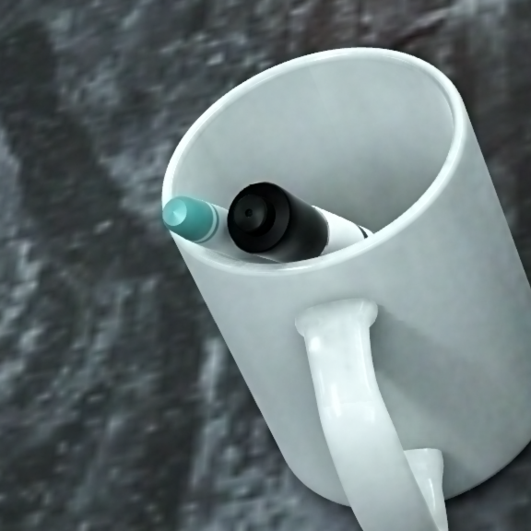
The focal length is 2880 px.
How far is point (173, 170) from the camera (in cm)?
74.4
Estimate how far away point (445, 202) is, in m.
0.708
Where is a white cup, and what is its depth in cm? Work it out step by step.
Location: (371, 371)
Edge pixels: (267, 69), (476, 485)
Apparent size = √((476 - 267)² + (485 - 69)²) = 466 px
True size ≈ 12.3 cm
Depth = focal length × true size / apparent size = 2880 × 12.3 / 466 = 76.0 cm
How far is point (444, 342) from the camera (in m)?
0.728
